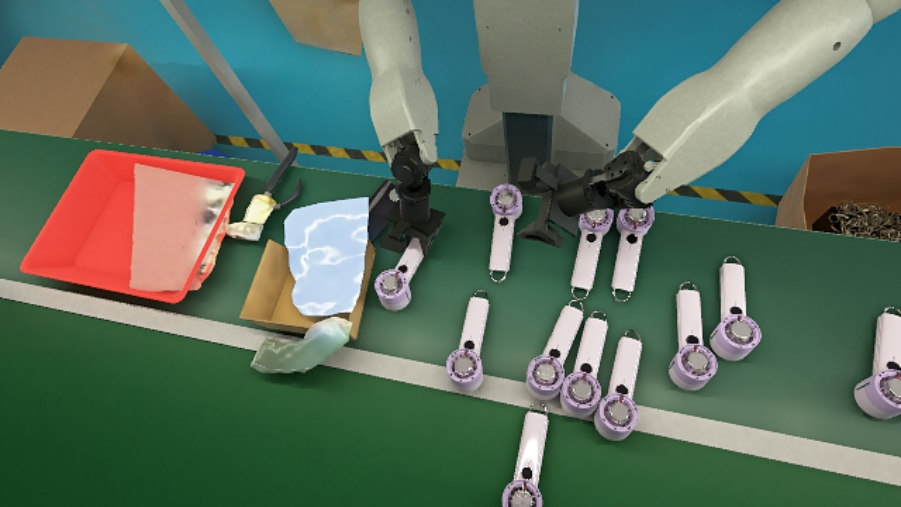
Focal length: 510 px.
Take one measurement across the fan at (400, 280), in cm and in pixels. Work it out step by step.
Physical span: about 13.1 cm
Opposite edges: (381, 302), (423, 256)
Span in the image = sqrt((423 - 381)^2 + (302 - 256)^2) = 62 px
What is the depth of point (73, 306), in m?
1.149
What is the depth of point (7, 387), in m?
1.093
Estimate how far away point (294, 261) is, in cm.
107.4
